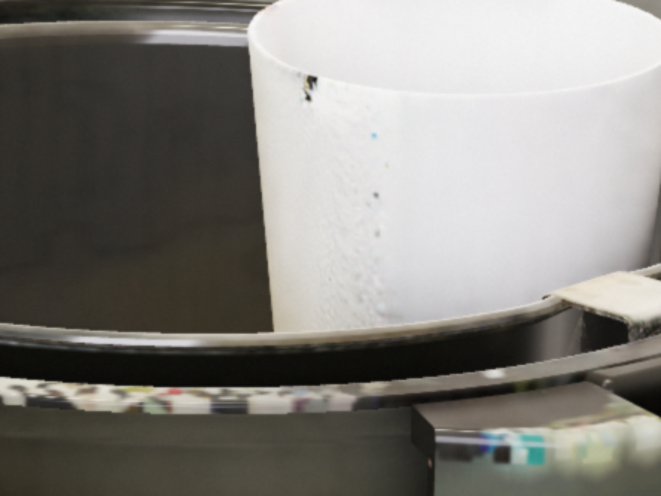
Operator: What's the z-distance of the spot at pixel (502, 155) from the camera? Give it in m.
Robot: 1.121 metres
Operator: What depth would a depth sensor at the camera report for the spot at pixel (435, 426)? Give it in m.
Robot: 1.009 metres
Operator: Can you estimate how far the spot at pixel (262, 48) is from the spot at pixel (611, 356)? Give it in m.
Robot: 0.130 metres
